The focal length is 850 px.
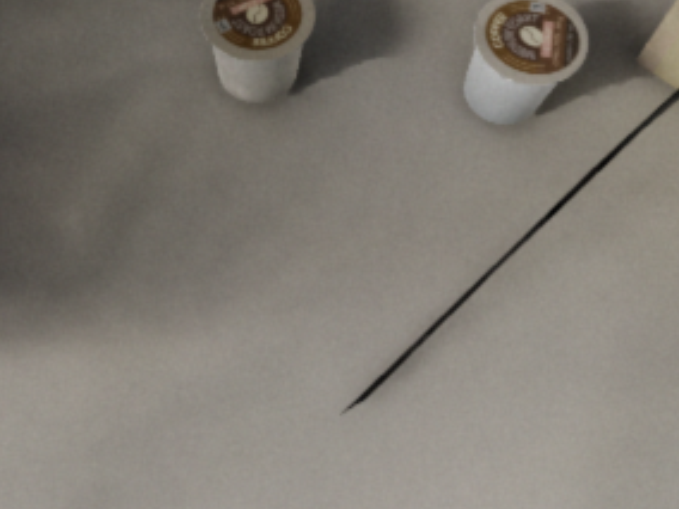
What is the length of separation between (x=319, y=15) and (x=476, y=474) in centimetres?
22.0

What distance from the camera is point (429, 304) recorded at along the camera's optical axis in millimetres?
362

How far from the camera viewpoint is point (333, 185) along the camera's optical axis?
1.242 ft

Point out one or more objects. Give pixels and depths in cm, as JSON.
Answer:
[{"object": "coffee pod", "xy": [510, 89], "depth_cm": 36.6}]

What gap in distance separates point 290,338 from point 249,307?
0.069ft

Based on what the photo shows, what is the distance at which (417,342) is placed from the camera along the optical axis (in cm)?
34.1

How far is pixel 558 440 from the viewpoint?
34.6 cm

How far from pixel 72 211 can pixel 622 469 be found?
24.0 cm

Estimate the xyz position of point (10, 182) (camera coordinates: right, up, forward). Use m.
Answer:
(-0.148, 0.032, 0.366)

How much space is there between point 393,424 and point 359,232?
0.262 ft

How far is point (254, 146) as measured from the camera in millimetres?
383

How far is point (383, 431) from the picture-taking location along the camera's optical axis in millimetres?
341

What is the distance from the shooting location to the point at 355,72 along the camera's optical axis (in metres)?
0.40

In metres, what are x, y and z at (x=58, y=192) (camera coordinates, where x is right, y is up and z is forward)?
(-0.125, 0.027, 0.366)

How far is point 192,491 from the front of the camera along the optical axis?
0.33m
